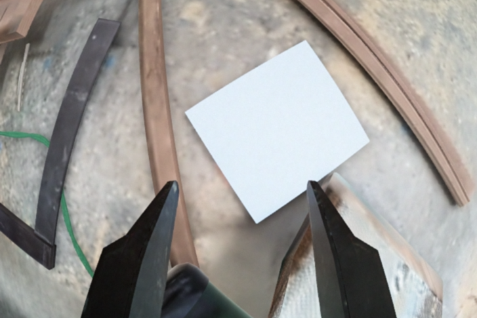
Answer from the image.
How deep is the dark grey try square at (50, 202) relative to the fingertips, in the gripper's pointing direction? Looks like 7.7 centimeters.
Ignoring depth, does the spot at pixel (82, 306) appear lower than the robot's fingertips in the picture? Yes.
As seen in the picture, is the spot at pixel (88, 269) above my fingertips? No.
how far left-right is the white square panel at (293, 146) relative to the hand 4.0 centimeters to the right, approximately.
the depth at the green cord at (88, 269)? About 22.6 centimeters.
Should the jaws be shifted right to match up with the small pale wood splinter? no
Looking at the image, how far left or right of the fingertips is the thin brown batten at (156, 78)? Something like 9.0 centimeters to the left.
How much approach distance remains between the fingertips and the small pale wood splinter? I'd say 18.6 centimeters.
